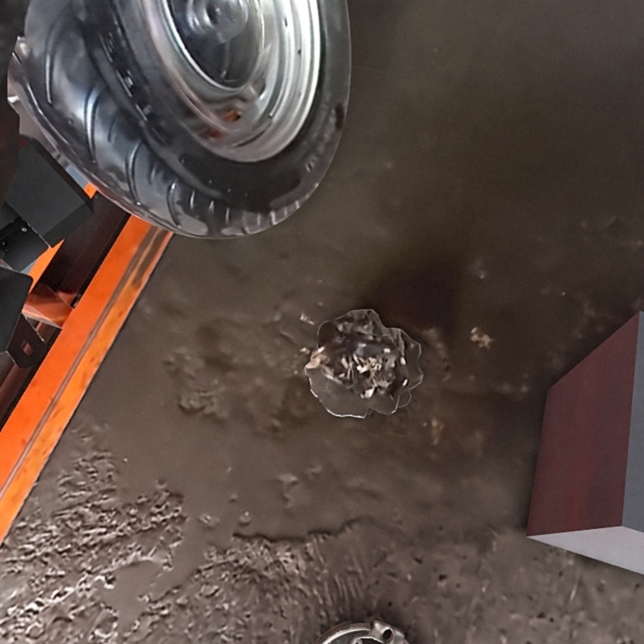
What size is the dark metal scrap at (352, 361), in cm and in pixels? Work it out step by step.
Actual size ≈ 11.1 cm
Edge pixels: (317, 338), (410, 400)
Size in pixels = √((410 − 317)² + (400 − 338)²) = 112 px
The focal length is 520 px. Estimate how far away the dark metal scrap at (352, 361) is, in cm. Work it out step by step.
Depth = focal length × actual size / size in pixels = 520 × 11.1 / 112 = 51.5 cm
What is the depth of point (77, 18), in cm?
33.1
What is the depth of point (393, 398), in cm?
50.2
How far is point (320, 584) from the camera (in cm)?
45.5
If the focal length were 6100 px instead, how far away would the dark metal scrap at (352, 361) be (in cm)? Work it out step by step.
Depth = focal length × actual size / size in pixels = 6100 × 11.1 / 112 = 604.6 cm
